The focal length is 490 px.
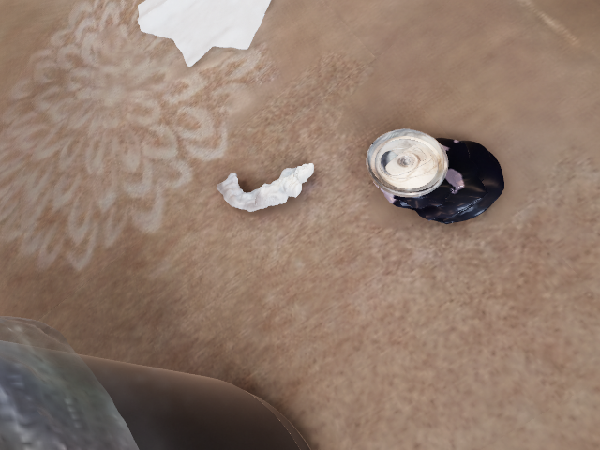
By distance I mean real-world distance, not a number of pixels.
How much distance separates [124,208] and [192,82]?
15.6 centimetres

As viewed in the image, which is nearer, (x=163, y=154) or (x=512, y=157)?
(x=512, y=157)

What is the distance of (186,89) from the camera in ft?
1.77

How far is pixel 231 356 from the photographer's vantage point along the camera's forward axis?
38.7 cm

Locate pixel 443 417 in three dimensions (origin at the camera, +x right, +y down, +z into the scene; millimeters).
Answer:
(89, 119, 303)

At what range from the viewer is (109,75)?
62.2 centimetres

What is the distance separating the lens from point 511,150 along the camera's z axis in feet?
1.14

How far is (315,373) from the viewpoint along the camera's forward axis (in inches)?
13.81

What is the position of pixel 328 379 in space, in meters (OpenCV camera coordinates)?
(0.020, 0.108, 0.345)

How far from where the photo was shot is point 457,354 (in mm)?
313

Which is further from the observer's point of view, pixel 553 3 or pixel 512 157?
pixel 553 3

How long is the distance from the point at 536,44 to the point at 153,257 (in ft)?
1.22

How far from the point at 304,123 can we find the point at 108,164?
9.68 inches

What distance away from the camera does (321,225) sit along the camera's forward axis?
396 mm

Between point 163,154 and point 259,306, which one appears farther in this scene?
point 163,154

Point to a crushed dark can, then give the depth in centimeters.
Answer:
(425, 173), 33.5 centimeters

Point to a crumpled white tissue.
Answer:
[262, 200]

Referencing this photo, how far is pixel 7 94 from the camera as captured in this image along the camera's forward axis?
0.73m

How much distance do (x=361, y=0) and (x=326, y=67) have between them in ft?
0.25
